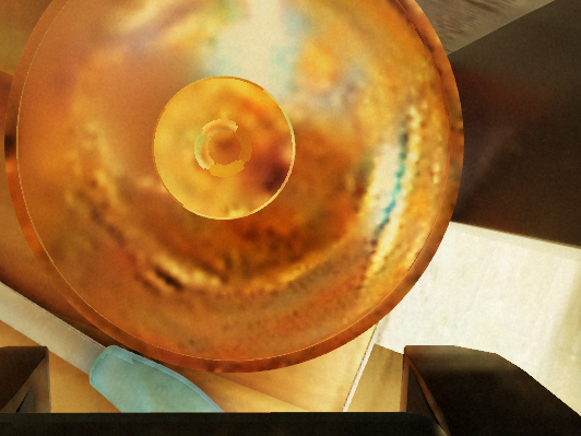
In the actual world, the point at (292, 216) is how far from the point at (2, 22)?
5.0 inches.
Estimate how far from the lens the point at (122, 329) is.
5.3 inches.
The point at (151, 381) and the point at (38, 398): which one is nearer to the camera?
The point at (38, 398).
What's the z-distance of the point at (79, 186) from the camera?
4.9 inches.
